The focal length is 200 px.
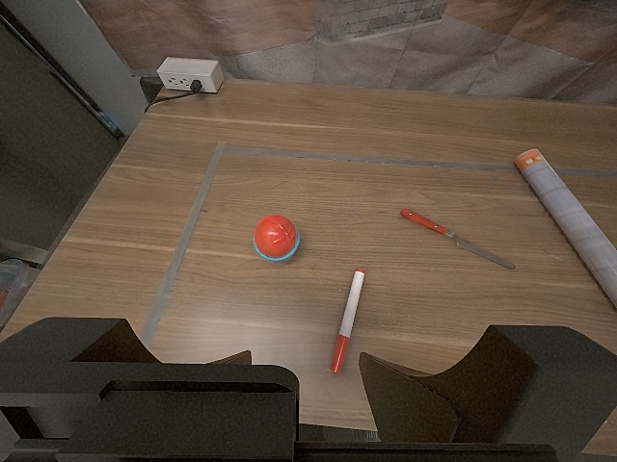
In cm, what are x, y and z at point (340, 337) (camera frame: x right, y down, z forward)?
(4.7, 15.5, 29.8)

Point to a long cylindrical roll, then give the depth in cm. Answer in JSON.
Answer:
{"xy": [548, 184], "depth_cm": 40.2}

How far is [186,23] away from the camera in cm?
53.2

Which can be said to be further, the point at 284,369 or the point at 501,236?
the point at 501,236

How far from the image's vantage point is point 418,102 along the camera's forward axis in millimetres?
552

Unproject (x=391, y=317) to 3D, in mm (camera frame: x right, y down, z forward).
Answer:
(132, 136, 323)

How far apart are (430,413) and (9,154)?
194.8cm

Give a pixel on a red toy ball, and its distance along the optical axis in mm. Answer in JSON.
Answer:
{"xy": [281, 240], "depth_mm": 291}

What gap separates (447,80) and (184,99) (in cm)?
72.2

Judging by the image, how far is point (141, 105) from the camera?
141.9cm

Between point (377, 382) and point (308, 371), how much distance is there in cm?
22.1

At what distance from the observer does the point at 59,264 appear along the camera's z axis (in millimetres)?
349

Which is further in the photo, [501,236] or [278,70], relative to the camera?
[278,70]

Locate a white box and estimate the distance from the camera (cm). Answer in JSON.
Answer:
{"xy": [209, 74], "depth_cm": 51.0}

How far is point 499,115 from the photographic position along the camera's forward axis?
0.535 metres

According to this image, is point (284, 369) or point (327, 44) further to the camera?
point (327, 44)

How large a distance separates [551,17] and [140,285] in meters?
0.987

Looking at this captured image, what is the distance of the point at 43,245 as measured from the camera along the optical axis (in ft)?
4.058

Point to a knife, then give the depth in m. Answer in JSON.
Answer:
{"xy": [479, 252], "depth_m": 0.369}

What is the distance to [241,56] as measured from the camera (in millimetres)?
556

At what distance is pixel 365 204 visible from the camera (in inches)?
16.19
